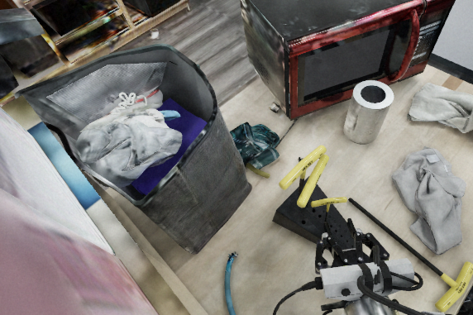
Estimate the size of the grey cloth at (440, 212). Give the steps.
Physical span ≈ 25.2 cm
Edge pixels: (418, 151), (453, 247)
Span in pixels = √((453 − 418)² + (247 − 151)²) = 102 px
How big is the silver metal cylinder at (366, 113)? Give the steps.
Physical span ≈ 18.1 cm
Edge pixels: (357, 143), (377, 81)
Span in pixels = √((377 − 357)² + (143 − 81)²) = 65 px
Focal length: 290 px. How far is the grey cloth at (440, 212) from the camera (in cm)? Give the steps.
Depth = focal length × physical span / span in pixels = 290 × 25.2 / 102 = 71.6 cm
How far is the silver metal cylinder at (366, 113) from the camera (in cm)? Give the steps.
Depth = focal length × physical span / span in pixels = 290 × 18.1 / 65 = 80.8 cm
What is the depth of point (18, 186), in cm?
25.3
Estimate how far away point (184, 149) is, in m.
0.648
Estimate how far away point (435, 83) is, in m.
0.961
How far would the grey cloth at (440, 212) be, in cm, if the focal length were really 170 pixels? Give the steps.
Depth = focal length × physical span / span in pixels = 170 × 25.2 / 102 = 42.0 cm
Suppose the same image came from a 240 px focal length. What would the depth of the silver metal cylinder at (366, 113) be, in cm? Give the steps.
Depth = focal length × physical span / span in pixels = 240 × 18.1 / 65 = 66.8 cm
